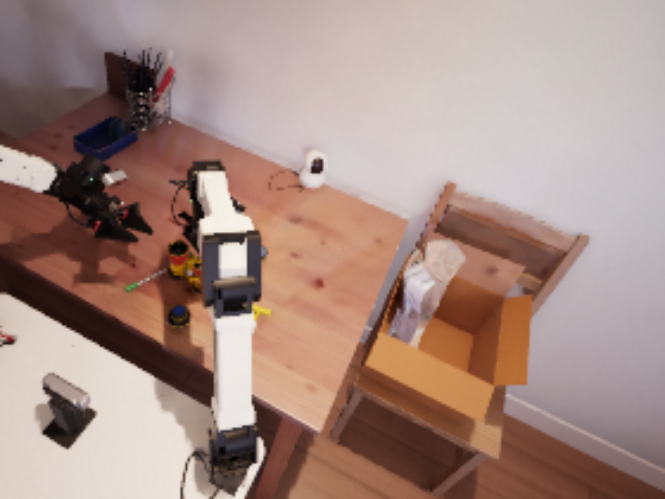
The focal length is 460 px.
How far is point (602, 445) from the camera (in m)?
1.699
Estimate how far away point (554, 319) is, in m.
1.481
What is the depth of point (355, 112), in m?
1.355
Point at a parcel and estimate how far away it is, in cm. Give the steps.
Location: (466, 302)
Edges: (430, 408), (489, 254)
Size in pixels = √((489 - 430)² + (408 - 254)²) = 165 px
Physical size ≈ 47.6 cm
Distance = focal length × physical size / size in pixels = 460 × 47.6 / 165 = 132.7 cm
